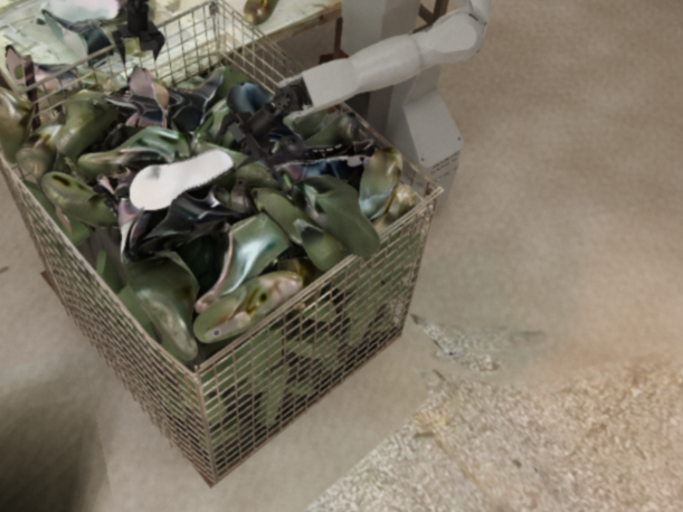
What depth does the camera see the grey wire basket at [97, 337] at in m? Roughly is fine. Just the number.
2.3

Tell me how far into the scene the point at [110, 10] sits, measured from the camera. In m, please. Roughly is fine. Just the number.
2.5

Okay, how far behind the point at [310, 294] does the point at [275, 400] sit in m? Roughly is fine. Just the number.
0.3

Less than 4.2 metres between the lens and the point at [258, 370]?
Yes.

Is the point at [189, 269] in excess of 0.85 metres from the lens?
Yes.

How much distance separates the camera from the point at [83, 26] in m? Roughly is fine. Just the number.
2.4

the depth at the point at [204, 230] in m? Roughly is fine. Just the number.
1.8

